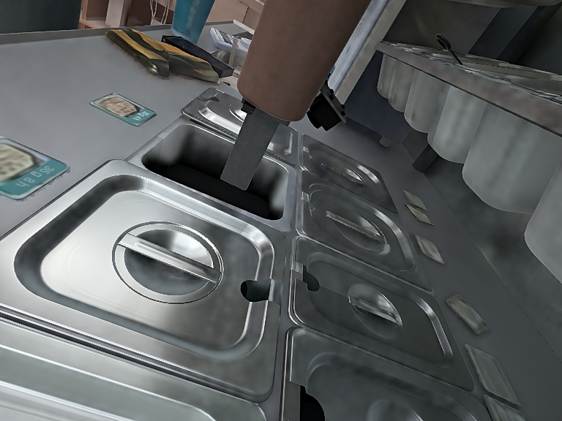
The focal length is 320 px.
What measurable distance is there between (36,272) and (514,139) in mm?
342

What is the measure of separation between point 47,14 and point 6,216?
69.2 cm

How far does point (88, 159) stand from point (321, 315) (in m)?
0.228

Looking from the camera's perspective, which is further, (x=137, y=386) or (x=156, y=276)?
(x=156, y=276)

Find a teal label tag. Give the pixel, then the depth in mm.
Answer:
[22,174], 218 mm

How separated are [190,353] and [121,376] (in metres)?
0.035

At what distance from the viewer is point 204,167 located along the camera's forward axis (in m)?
0.446

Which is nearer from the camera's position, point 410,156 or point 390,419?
point 390,419

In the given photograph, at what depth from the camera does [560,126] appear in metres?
0.181

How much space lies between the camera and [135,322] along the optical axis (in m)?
0.182

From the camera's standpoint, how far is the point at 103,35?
51.3 cm

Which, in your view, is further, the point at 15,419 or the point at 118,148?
the point at 118,148

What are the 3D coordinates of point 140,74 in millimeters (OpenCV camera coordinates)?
(-202, -196, 457)

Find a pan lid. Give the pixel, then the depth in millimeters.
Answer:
(113, 285), 194 millimeters

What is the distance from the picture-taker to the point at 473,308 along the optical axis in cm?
37.3

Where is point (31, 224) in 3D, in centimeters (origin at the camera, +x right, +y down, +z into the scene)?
(-14.9, 0.8, 19.0)

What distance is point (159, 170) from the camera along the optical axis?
1.284 ft

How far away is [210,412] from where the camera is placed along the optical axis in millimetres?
156

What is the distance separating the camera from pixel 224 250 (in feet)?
0.861
